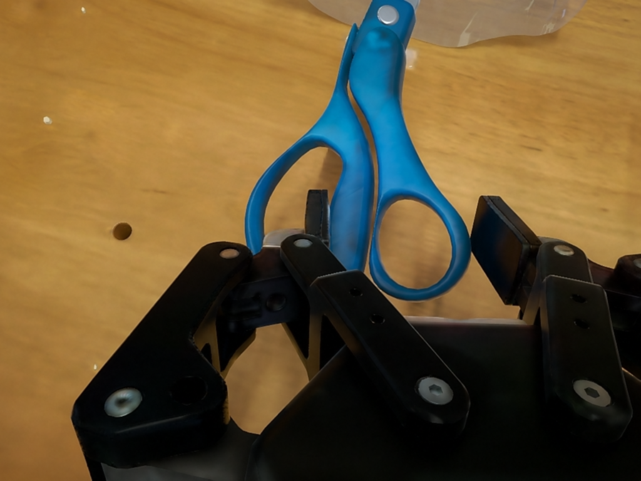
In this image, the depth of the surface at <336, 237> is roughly 6.3 in.
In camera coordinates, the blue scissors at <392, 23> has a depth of 7.0 in.
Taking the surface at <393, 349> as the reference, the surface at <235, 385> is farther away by 4.9 in.
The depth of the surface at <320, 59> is 10.1 in.
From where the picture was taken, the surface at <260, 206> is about 6.4 in away.
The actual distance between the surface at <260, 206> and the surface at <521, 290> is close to 3.6 in.
